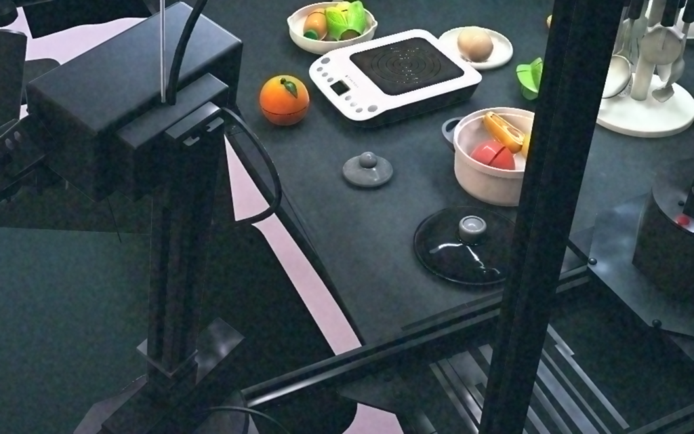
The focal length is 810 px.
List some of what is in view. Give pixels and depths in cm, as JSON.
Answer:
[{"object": "stove", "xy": [418, 69], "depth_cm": 102.6}, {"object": "toy lid", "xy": [481, 255], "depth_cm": 79.6}, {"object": "orange", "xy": [293, 98], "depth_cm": 95.9}, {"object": "gray lid", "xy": [371, 165], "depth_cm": 89.9}]

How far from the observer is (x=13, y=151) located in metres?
0.36

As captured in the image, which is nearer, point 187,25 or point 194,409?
point 187,25

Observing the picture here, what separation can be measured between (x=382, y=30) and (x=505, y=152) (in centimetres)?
38.9

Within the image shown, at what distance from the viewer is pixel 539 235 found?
1.304ft

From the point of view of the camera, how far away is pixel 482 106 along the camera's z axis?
102.4 cm

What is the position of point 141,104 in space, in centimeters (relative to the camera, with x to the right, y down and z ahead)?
(-8.8, -4.8, 34.8)

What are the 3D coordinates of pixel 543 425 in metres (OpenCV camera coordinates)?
(0.161, 0.171, 0.668)

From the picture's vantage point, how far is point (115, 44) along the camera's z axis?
14.48 inches

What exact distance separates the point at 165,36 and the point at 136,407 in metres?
0.25

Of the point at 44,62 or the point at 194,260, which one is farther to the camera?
the point at 44,62

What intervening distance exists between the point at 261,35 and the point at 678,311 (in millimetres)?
698

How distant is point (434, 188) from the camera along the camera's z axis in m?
0.90

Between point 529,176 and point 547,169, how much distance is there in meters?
0.02

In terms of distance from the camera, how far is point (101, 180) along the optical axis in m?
0.35

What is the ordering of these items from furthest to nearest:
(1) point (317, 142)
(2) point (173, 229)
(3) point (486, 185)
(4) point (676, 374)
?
(1) point (317, 142), (3) point (486, 185), (4) point (676, 374), (2) point (173, 229)

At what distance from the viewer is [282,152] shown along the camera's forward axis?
0.95 meters

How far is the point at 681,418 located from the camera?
650mm
